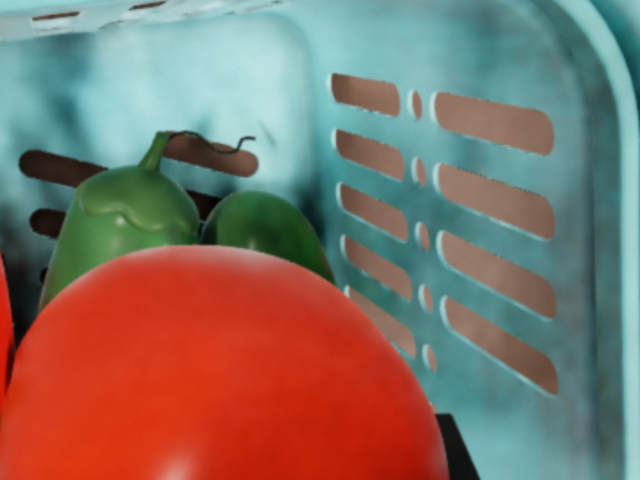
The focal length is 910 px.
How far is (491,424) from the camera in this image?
0.700ft

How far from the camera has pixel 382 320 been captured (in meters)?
0.317

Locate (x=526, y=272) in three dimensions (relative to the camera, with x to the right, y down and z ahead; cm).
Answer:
(7.3, 1.2, 32.9)

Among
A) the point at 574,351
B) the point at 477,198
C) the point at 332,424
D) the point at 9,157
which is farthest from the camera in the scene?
the point at 477,198

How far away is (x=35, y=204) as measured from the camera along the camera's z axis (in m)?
0.269

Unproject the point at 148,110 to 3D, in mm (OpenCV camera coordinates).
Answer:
(-52, -39, 272)

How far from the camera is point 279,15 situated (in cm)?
27.3

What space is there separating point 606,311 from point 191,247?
0.247 feet

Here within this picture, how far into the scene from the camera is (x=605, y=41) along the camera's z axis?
146 millimetres

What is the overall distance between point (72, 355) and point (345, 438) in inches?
1.46

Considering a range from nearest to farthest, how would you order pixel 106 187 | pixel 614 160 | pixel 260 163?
pixel 614 160
pixel 106 187
pixel 260 163

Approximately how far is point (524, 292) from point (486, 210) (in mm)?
36

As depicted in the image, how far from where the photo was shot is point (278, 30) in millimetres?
278

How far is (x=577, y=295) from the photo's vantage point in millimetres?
171

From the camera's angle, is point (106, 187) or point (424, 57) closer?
point (424, 57)

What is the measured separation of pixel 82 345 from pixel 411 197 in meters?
0.127

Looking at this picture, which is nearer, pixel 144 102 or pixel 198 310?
pixel 198 310

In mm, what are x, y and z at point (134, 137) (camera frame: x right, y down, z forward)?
(-56, -31, 273)

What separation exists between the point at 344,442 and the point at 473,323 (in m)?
0.223

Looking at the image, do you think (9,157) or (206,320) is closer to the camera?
(206,320)

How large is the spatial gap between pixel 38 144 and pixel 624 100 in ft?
0.577

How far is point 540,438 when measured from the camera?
0.635ft

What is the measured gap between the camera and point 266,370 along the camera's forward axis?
11.2 centimetres
